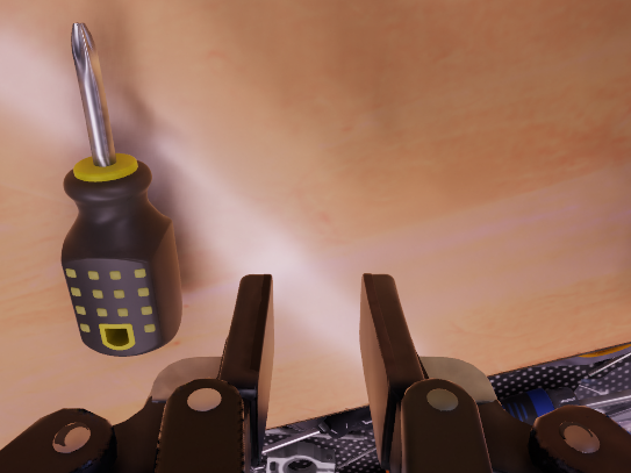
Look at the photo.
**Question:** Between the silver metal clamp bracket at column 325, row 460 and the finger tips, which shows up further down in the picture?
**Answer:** the silver metal clamp bracket at column 325, row 460

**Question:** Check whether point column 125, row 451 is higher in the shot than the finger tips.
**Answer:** no

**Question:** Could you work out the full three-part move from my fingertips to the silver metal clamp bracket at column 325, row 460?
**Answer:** 0.010 m right, then 0.264 m down, then 0.168 m forward

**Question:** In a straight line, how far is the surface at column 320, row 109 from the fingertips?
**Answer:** 0.062 m

